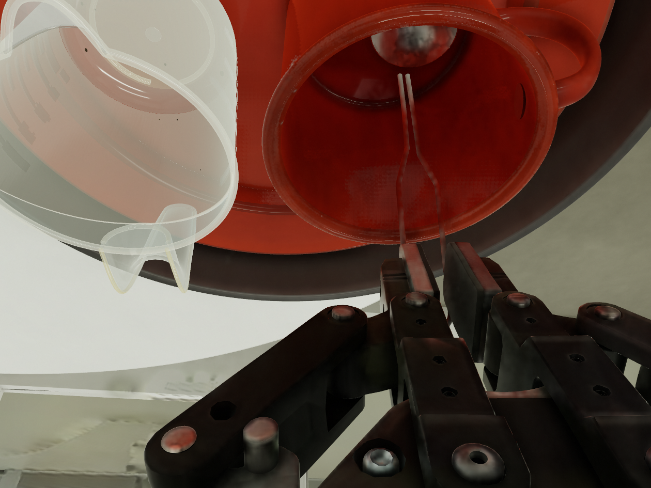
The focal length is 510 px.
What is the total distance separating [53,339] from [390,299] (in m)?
0.399

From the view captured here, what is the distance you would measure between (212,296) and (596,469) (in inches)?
13.74

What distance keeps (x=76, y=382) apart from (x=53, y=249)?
1.141 meters

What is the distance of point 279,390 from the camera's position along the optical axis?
0.095 m

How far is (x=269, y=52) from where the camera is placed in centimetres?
22.4

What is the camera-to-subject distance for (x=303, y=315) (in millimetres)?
425

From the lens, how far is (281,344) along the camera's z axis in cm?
10.8

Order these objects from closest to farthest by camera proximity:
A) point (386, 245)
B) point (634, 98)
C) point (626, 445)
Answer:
point (626, 445) < point (634, 98) < point (386, 245)

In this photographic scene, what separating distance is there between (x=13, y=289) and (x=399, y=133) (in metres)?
0.322

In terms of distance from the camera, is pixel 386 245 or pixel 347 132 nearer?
pixel 347 132

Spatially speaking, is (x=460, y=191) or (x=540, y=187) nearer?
(x=460, y=191)

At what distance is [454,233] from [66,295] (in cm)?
29.5

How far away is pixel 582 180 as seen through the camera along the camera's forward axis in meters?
0.242

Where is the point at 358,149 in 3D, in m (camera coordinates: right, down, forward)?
(0.014, -0.041, 0.220)

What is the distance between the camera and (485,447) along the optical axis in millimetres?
69

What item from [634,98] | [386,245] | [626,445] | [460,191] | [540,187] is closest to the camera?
[626,445]

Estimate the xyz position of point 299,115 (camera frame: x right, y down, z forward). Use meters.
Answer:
(-0.010, -0.051, 0.203)

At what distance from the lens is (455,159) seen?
203mm

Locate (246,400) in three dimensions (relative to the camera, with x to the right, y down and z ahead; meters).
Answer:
(-0.014, 0.028, 0.092)

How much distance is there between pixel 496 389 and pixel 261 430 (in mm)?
65

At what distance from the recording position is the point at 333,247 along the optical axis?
298 millimetres

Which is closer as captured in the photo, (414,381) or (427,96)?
(414,381)

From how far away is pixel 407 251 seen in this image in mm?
156
